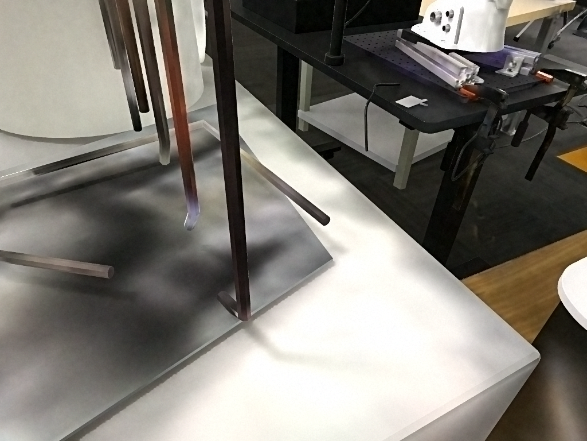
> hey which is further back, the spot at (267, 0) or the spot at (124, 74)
spot at (267, 0)
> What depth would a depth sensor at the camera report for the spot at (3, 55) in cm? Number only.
15.0
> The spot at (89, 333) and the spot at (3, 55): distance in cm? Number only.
11.3
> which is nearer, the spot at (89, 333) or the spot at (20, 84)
spot at (89, 333)
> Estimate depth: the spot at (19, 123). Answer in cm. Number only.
16.7
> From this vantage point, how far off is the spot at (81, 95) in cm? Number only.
16.0
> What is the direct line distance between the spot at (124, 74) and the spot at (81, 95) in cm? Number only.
3.2
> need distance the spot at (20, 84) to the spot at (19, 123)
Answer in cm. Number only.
1.8
